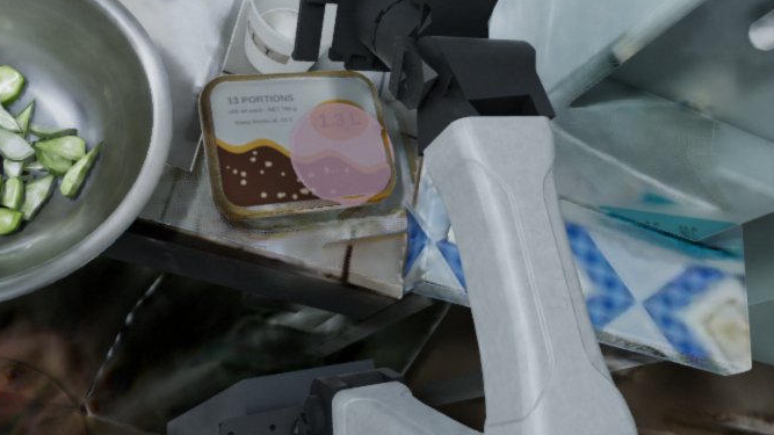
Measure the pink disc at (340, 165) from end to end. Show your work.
Real size: about 11.9 cm
Edges: (329, 103), (348, 206)
Size in pixels = sqrt((348 - 329)^2 + (206 - 103)^2) = 105 px
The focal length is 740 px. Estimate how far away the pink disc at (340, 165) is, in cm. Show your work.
Distance from the camera = focal length * real size / size in pixels = 740 * 11.9 / 105 = 83.9 cm
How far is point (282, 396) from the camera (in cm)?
74.8
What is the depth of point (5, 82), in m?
0.747
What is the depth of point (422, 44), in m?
0.447
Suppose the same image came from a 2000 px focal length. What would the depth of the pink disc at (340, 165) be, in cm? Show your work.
Distance from the camera = focal length * real size / size in pixels = 2000 * 11.9 / 105 = 226.7 cm
